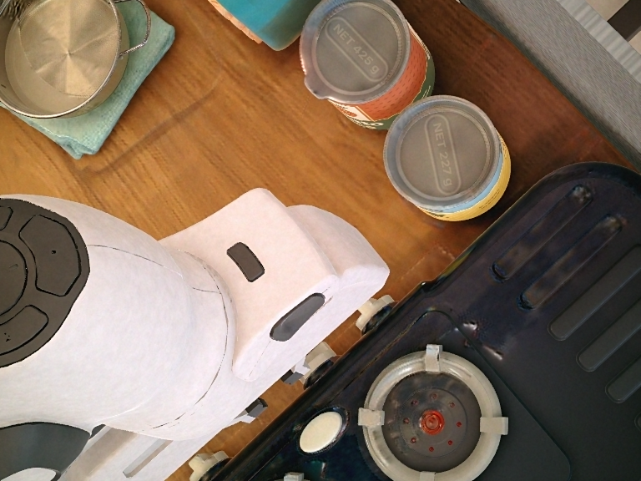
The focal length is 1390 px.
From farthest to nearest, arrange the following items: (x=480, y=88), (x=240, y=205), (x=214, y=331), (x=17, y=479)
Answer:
(x=480, y=88)
(x=240, y=205)
(x=214, y=331)
(x=17, y=479)

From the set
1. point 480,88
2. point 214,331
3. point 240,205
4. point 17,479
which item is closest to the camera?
point 17,479

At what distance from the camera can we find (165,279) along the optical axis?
58.2 cm

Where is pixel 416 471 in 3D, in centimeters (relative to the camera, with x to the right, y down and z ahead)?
(5.4, 13.0, 78.1)

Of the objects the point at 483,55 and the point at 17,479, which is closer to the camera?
the point at 17,479

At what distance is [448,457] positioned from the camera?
78.0 cm

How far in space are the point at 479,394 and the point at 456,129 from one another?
153mm

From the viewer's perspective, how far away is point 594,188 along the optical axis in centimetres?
78.1

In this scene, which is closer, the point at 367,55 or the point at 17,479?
the point at 17,479

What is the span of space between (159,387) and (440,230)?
0.30m

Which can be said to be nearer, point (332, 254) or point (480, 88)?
point (332, 254)

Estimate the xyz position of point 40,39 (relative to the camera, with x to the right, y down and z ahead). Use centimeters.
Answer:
(-18.6, -13.4, 92.4)

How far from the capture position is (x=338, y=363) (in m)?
0.81

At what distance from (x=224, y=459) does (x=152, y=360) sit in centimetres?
27.0

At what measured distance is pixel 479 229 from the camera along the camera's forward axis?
0.84 meters

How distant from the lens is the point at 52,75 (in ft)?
3.01

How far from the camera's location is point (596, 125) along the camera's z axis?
2.866ft

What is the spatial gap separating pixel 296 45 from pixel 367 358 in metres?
0.21

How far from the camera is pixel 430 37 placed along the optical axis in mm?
862

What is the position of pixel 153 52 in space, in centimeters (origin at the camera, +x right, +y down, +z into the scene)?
(-10.9, -12.2, 90.2)

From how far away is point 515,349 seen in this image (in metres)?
0.78

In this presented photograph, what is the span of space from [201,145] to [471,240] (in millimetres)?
186

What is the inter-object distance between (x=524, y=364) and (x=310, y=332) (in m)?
0.13
